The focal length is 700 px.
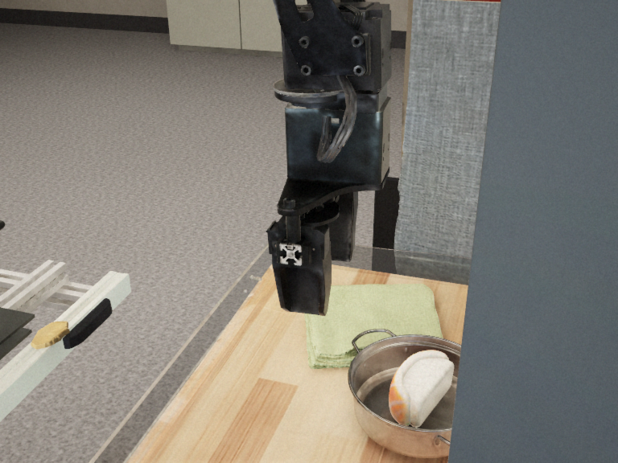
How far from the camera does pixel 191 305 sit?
168.5 centimetres

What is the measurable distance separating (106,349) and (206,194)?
2.720 feet

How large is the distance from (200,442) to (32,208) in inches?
75.13

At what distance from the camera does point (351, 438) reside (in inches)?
17.96

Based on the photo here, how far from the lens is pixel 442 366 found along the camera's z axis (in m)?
0.48

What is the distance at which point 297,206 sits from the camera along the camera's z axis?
1.016ft

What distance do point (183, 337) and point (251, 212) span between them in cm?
65.3

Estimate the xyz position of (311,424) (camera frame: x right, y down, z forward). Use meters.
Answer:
(0.001, 0.130, 0.468)

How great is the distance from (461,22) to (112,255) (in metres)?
1.53

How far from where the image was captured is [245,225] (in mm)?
2063

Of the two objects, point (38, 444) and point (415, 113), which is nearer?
point (415, 113)

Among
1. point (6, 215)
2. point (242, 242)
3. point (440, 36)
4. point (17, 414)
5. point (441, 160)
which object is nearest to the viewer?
point (440, 36)

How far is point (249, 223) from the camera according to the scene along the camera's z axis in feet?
6.81

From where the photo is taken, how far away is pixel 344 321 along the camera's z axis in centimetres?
56.2

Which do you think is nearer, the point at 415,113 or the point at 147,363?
the point at 415,113

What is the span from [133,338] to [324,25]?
4.491 ft

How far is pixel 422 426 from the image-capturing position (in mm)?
464

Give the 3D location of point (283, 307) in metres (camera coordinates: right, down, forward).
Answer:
(-0.013, 0.038, 0.348)

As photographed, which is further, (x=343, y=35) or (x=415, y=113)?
(x=415, y=113)

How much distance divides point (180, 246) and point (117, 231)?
8.58 inches

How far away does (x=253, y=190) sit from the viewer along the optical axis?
2292 mm

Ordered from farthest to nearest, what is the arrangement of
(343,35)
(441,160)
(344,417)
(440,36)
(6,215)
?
1. (6,215)
2. (441,160)
3. (440,36)
4. (344,417)
5. (343,35)

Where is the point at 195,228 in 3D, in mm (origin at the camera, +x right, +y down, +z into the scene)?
(-334, -8, 2047)
